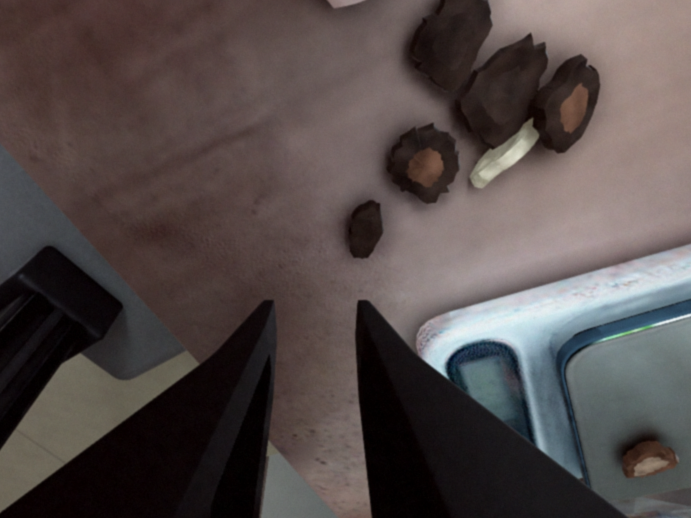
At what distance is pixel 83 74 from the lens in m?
0.125

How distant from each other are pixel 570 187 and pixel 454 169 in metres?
0.047

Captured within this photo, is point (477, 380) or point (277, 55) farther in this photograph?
point (477, 380)

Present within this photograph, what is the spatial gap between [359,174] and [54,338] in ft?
2.046

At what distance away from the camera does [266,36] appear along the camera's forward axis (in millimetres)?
122

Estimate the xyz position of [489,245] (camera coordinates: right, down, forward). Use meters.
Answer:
(0.057, -0.006, 0.168)

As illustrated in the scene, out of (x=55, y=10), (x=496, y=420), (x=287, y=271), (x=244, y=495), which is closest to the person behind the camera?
(x=496, y=420)

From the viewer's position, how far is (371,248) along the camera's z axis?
0.520ft

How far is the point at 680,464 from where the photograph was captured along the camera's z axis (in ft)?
0.673

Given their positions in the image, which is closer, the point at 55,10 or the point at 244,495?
the point at 244,495

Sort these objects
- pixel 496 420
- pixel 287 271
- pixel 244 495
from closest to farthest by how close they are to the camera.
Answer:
pixel 496 420 < pixel 244 495 < pixel 287 271

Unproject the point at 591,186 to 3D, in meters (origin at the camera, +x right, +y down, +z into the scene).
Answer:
(0.089, -0.027, 0.155)

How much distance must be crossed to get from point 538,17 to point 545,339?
0.120m

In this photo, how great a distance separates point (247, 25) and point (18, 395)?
586mm

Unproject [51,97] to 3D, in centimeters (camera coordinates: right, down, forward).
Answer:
(-9.9, -5.4, 12.8)

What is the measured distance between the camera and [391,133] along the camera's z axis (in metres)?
0.140

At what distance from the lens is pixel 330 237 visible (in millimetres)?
163

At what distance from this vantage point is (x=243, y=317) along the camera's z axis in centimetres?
18.5

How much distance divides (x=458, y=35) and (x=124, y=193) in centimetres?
12.7

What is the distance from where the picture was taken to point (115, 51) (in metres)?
0.122

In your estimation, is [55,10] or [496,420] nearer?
[496,420]

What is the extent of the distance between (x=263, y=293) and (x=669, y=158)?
0.160m

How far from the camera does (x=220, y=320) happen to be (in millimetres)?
186
